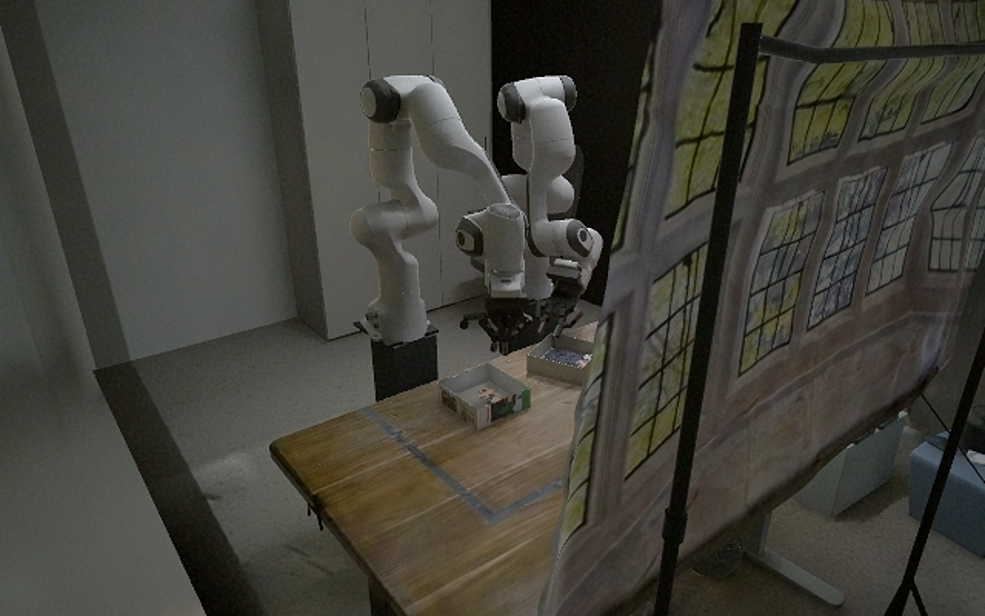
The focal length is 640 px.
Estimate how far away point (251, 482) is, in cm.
259.6
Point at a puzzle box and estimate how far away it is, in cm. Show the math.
Position in the image: (459, 388)
Edges: (447, 409), (521, 382)
Apparent span = sqrt((521 - 447)**2 + (409 - 382)**2) = 79 px
Real span ~ 18.2 cm
Distance from the camera = focal length * real span / apparent span = 640 * 18.2 / 79 = 147.4 cm
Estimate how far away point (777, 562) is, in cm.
214.3
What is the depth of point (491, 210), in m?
1.356
